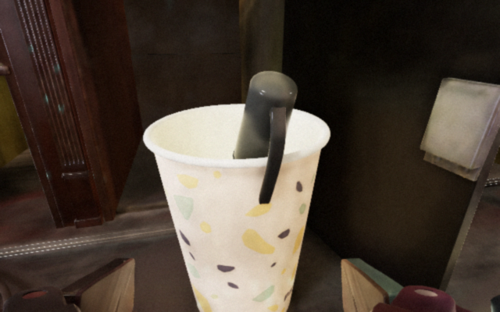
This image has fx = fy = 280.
### Quick check: fingertips to the spot at pixel (311, 217), along the approach axis, how far? Don't use digits.
ninety-three millimetres

### What left-right shift would put the TCP in line with the spot at pixel (471, 248)? Don't use digits.
right by one hundred seventy-five millimetres

### Is the spot at pixel (311, 217) sitting left or right of the fingertips?
right

### How far are the pincers' tips from the spot at pixel (373, 118)? Don't use digits.
one hundred five millimetres

### Distance the end effector must still advance to draw even with the spot at pixel (471, 248)? Don't use digits.
eighty-nine millimetres

